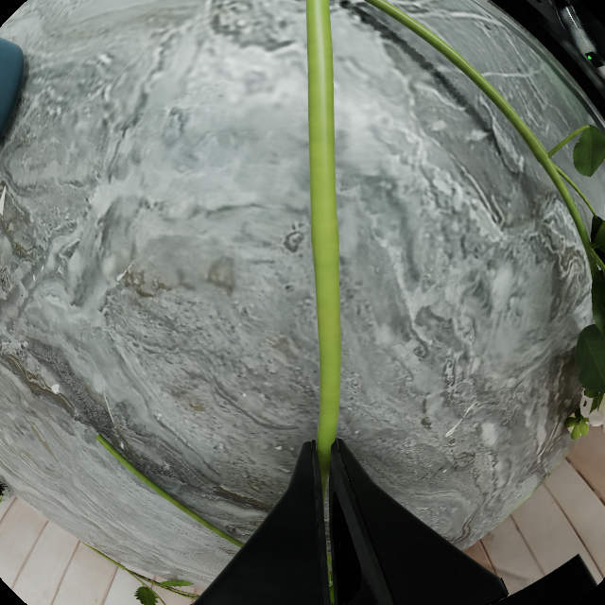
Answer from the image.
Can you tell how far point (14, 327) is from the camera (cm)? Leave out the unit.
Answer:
12.2
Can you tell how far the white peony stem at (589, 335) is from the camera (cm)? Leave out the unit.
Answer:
9.2
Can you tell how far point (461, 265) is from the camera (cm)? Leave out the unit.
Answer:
11.8
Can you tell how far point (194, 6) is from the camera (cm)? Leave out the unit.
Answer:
7.5
